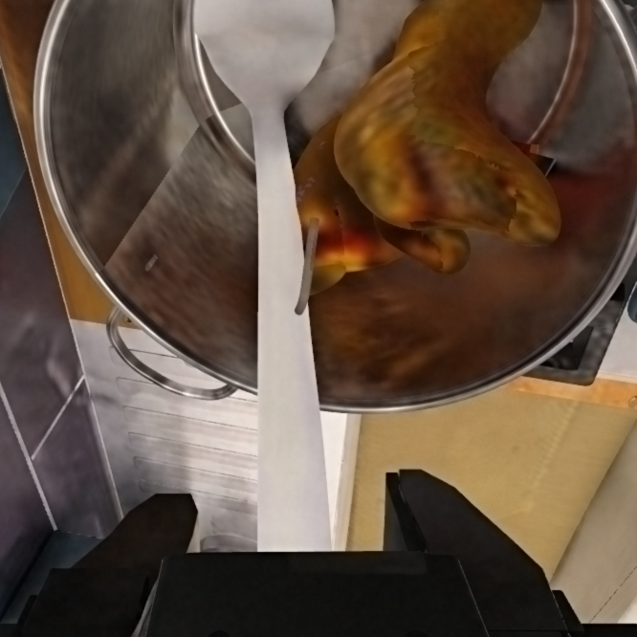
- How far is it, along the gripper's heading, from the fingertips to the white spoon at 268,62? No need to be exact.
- ~5cm.
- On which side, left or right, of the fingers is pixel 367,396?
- Right.
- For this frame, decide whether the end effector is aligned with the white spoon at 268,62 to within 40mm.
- No.
